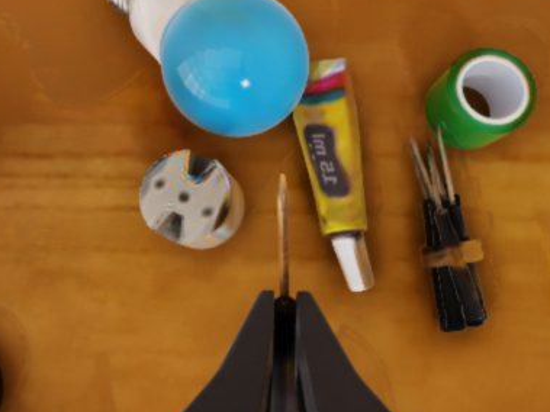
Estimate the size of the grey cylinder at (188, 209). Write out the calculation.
Real span ≈ 3.3 cm
Edges: (177, 243), (207, 157)
Span in pixels = √((207 - 177)² + (243 - 157)²) = 91 px
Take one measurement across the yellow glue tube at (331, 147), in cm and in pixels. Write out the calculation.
Real span ≈ 2.5 cm
Edges: (303, 152), (359, 144)
Span in pixels = √((359 - 303)² + (152 - 144)²) = 57 px
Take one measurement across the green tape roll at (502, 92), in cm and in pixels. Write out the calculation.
Real span ≈ 3.5 cm
Edges: (448, 68), (512, 131)
Span in pixels = √((512 - 448)² + (131 - 68)²) = 90 px
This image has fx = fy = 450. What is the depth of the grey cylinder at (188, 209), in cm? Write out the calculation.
Depth = focal length · real span / span in pixels = 450 · 3.3 / 91 = 16.3 cm
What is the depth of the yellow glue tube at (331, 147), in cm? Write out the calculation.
Depth = focal length · real span / span in pixels = 450 · 2.5 / 57 = 19.7 cm
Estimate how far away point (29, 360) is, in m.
0.183
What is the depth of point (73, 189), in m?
0.199
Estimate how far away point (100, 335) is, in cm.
18.6
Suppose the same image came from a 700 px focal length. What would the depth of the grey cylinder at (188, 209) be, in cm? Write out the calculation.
Depth = focal length · real span / span in pixels = 700 · 3.3 / 91 = 25.4 cm
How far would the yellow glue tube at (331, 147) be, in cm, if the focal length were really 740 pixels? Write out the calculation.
Depth = focal length · real span / span in pixels = 740 · 2.5 / 57 = 32.5 cm
